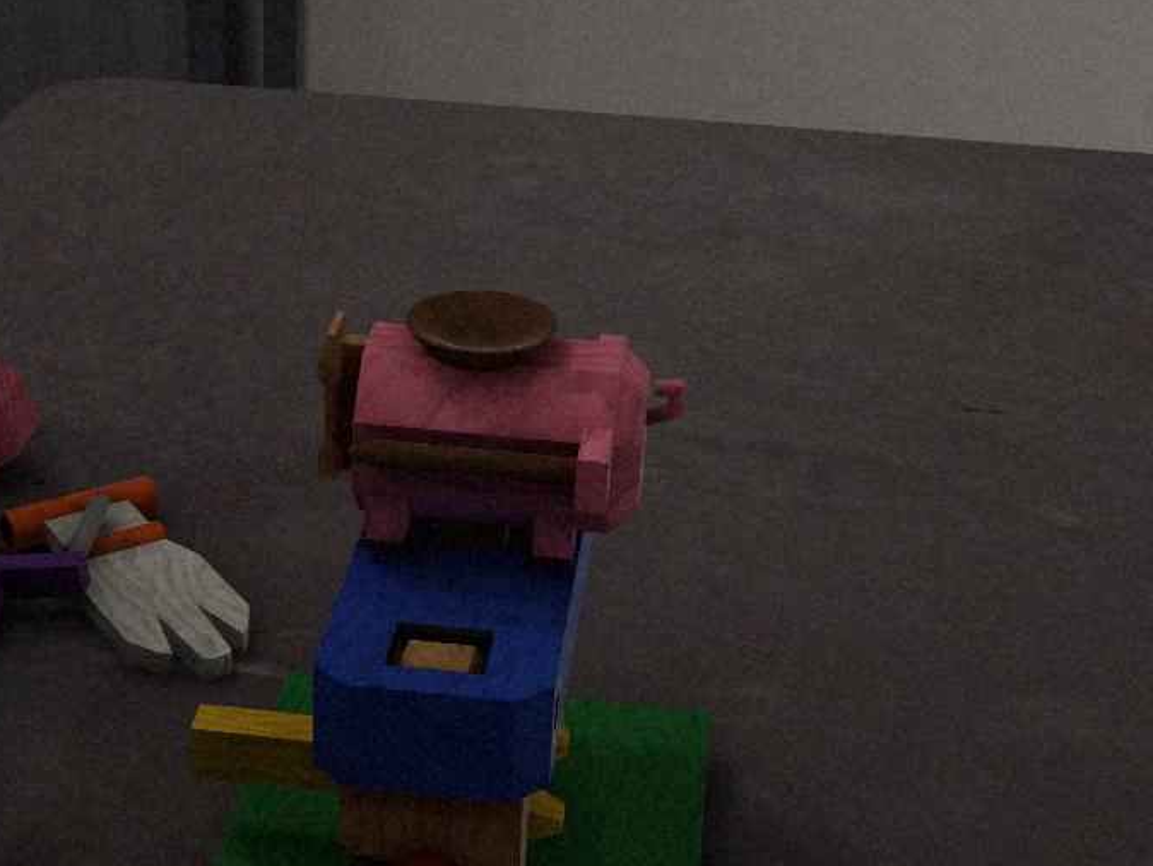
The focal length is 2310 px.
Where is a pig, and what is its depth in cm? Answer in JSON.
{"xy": [443, 415], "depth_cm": 55.8}
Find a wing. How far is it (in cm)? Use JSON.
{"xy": [129, 560], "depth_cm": 78.2}
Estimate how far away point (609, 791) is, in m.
0.661
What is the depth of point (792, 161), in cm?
120.8
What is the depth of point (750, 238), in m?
1.105
